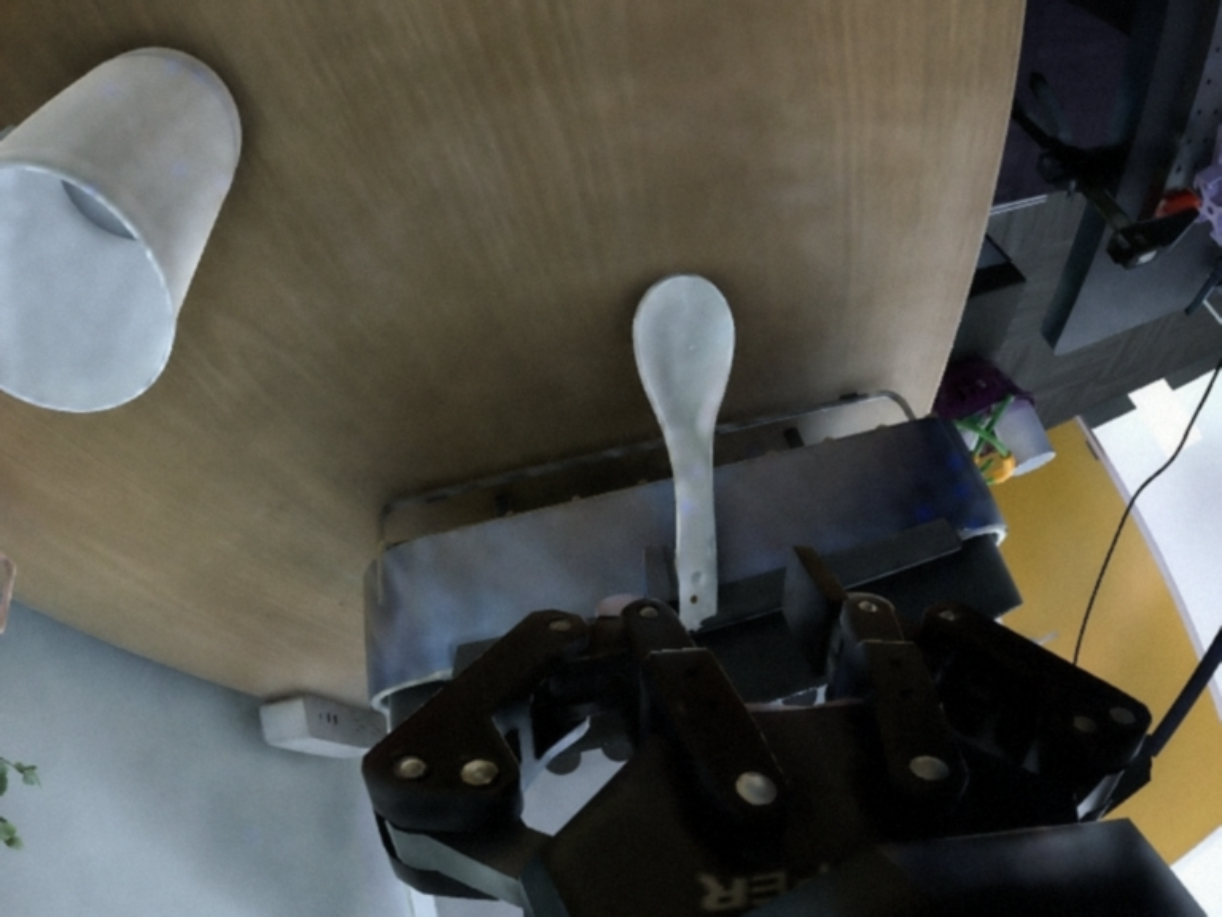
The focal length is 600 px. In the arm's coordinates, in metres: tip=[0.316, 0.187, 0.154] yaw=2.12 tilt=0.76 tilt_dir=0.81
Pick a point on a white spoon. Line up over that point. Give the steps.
White spoon: pixel (689, 309)
Spot straight below the gripper: (623, 290)
Gap right in the picture ≈ 0.028 m
Gap up in the picture ≈ -0.010 m
Picture right, in the arm's axes = (cos(yaw), sin(yaw)) = (cos(2.12), sin(2.12)) = (-0.522, 0.853)
Picture up, in the arm's axes = (-sin(yaw), cos(yaw)) = (-0.853, -0.522)
Move = gap right × picture right + gap up × picture up = 0.028 × (-0.522, 0.853) + (-0.010) × (-0.853, -0.522) = (-0.006, 0.029) m
New position = tip + move = (0.316, 0.187) + (-0.006, 0.029) = (0.310, 0.216) m
Distance to move = √((-0.006)² + 0.029²) = 0.030 m
Lined up before the move (within 0.02 m)? 0.030 ≥ 0.02, so no
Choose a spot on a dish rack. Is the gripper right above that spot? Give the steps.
Dish rack: pixel (502, 585)
Spot straight below the gripper: (623, 290)
Gap right in the picture ≈ -0.069 m
Gap up in the picture ≈ -0.060 m
Picture right, in the arm's axes = (cos(yaw), sin(yaw)) = (cos(2.12), sin(2.12)) = (-0.522, 0.853)
Picture up, in the arm's axes = (-sin(yaw), cos(yaw)) = (-0.853, -0.522)
Move = gap right × picture right + gap up × picture up = -0.069 × (-0.522, 0.853) + (-0.060) × (-0.853, -0.522) = (0.087, -0.028) m
New position = tip + move = (0.316, 0.187) + (0.087, -0.028) = (0.403, 0.159) m
Distance to move = √(0.087² + (-0.028)²) = 0.091 m
Lined up (within 0.02 m)? 0.091 ≥ 0.02, so no
